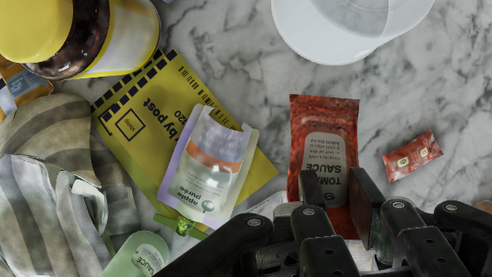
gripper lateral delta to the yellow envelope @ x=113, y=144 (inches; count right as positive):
-7
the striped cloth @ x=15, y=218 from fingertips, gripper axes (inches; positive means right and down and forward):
[-11, 4, 5]
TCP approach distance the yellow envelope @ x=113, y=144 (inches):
7
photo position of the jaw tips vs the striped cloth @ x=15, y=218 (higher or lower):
higher
